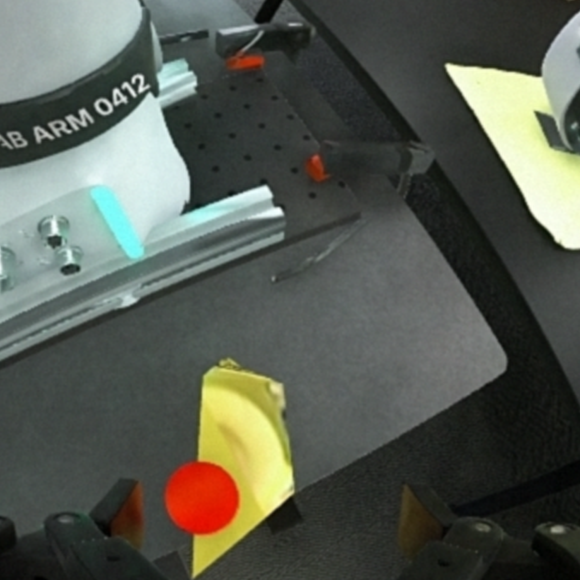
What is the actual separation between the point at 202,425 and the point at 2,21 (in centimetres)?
19.5

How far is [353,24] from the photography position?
0.693 meters

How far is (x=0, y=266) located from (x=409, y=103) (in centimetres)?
54.2

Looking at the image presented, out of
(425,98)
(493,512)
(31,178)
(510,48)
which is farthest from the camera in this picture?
(493,512)

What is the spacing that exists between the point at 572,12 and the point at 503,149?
1.965 feet

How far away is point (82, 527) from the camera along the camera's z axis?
0.302 feet

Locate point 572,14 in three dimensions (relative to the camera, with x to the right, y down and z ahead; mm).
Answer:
(606, -603, 858)

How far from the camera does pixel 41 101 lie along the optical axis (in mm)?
188

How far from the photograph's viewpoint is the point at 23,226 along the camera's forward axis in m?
0.240

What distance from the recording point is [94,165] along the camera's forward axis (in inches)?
9.14

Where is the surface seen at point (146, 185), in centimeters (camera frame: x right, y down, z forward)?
(-8.1, -6.1, 27.6)

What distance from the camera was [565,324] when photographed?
0.499m

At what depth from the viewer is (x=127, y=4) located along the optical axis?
0.193 metres

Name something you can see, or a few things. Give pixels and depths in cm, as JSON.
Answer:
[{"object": "emergency stop box", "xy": [206, 497], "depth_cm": 19.6}]

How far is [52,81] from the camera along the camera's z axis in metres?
0.185

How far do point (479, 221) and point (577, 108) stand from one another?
20.4cm

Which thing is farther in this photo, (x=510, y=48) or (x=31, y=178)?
(x=510, y=48)
